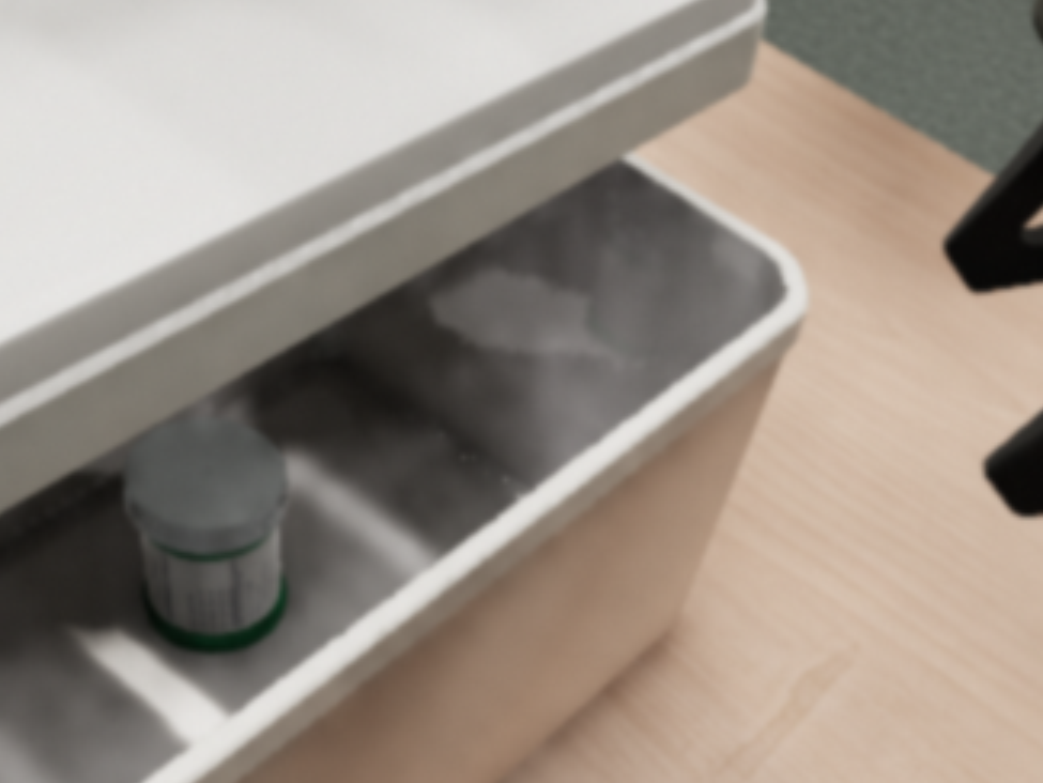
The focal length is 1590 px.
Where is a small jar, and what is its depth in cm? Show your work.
Position in the image: (219, 588)
Opposite edges: (141, 595), (285, 588)
Apparent size = sqrt((285 - 141)^2 + (595 - 588)^2) = 144 px
True size ≈ 3.9 cm
Distance = focal length * true size / apparent size = 1590 * 3.9 / 144 = 43.1 cm
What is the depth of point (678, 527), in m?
0.42
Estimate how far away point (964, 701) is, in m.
0.49
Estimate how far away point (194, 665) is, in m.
0.44
